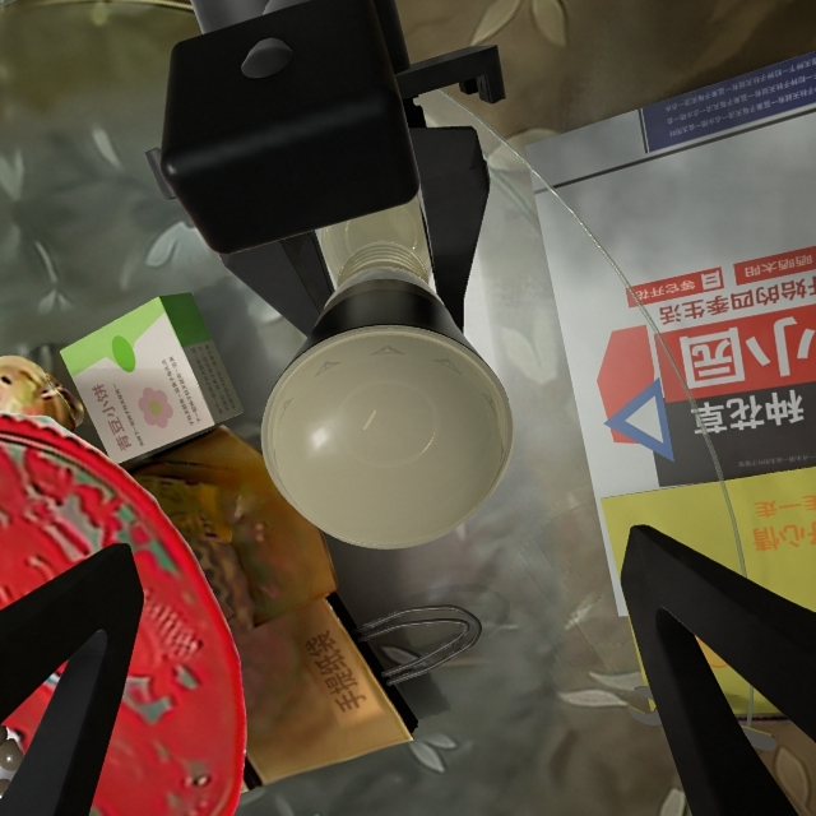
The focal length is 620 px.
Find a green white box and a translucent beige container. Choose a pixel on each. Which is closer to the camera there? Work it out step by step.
Green white box: pixel (163, 353), depth ≈ 39.7 cm
Translucent beige container: pixel (385, 444), depth ≈ 12.5 cm
Compare the depths: 12.5 < 39.7
Answer: translucent beige container
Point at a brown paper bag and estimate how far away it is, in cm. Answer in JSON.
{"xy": [296, 698], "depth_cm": 45.5}
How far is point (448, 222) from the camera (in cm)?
18.6
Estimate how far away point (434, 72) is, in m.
0.165
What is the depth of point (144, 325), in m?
0.397
